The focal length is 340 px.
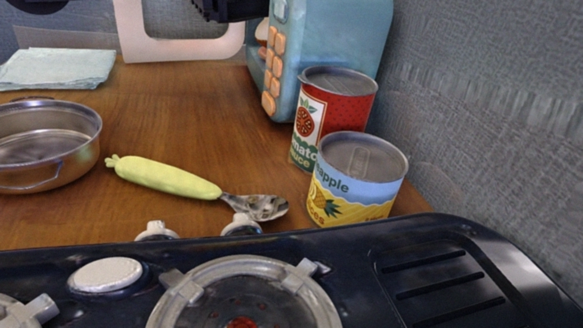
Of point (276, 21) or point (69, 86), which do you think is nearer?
point (276, 21)

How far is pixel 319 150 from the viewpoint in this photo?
0.818 feet

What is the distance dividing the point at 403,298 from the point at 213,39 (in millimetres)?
459

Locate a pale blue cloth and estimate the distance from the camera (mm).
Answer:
(87, 62), 428 mm

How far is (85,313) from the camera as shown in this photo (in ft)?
0.476

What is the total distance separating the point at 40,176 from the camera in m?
0.241

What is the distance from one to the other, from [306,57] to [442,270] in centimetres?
22.3

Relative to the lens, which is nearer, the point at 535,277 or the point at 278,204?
the point at 535,277

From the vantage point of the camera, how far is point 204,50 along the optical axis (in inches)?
20.26

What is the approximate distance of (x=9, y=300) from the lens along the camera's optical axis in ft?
0.452

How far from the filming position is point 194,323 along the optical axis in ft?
0.472

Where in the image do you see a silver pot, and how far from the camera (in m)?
(59, 149), 0.295 m

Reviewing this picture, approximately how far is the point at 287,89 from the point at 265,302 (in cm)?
23.4

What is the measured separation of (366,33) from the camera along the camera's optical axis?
1.108 feet

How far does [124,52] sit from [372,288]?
44.9 centimetres

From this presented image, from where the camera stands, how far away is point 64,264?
159 mm

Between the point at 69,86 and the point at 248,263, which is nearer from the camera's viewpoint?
the point at 248,263

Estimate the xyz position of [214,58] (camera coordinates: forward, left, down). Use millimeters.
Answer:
(528, 118, -162)

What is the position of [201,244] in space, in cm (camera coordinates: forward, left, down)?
(17.9, 4.6, 4.2)

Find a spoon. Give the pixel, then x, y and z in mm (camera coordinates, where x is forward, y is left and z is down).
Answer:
(197, 186), at (264, 72, 17)
